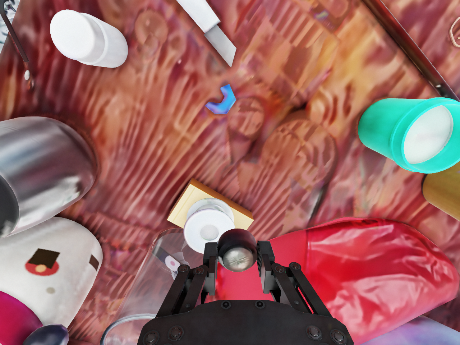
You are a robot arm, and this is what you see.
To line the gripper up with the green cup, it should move 0.163 metres to the right and 0.081 metres up.
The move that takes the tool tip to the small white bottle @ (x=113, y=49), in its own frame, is 0.104 metres to the left, 0.140 metres up and 0.088 metres forward.
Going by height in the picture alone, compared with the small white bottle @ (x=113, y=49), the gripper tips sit lower.
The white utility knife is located 0.208 metres from the end effector's fingertips.
